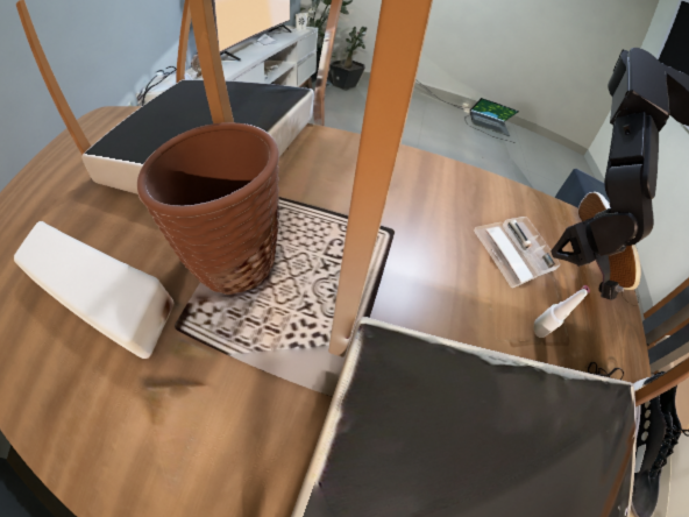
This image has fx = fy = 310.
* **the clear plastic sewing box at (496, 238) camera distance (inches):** 20.5
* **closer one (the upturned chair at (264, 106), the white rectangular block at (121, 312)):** white rectangular block
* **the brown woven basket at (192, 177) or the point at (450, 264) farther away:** point at (450, 264)
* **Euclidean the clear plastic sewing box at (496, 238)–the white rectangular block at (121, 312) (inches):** 23.9
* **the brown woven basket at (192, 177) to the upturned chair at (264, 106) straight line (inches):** 11.9
